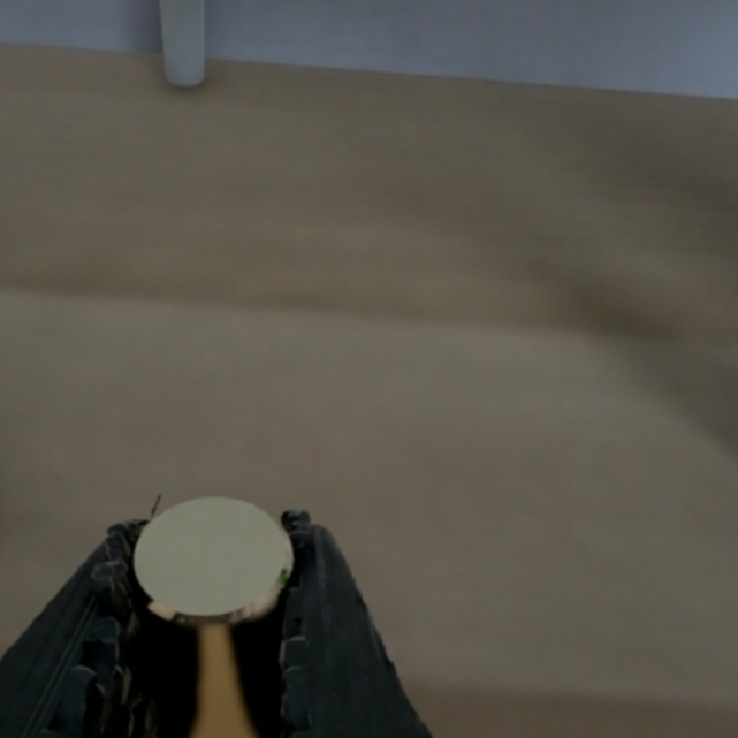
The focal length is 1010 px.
in the picture how much farther away the spot at pixel column 547, row 107 is than the spot at pixel column 269, row 598
Use cm. By about 23.8 cm.
Which is farther out, the spot at pixel column 193, row 99 or the spot at pixel column 598, row 704? The more distant is the spot at pixel column 193, row 99.
Is it the spot at pixel column 219, row 85 or the spot at pixel column 223, row 400 that's closer to the camera? The spot at pixel column 223, row 400 is nearer the lens.
what depth is the spot at pixel column 142, row 434 at
Use cm. Around 20.0 cm.
how far between the spot at pixel column 598, row 704 and the spot at pixel column 269, row 598
Use cm. Roughly 10.0 cm in a straight line.
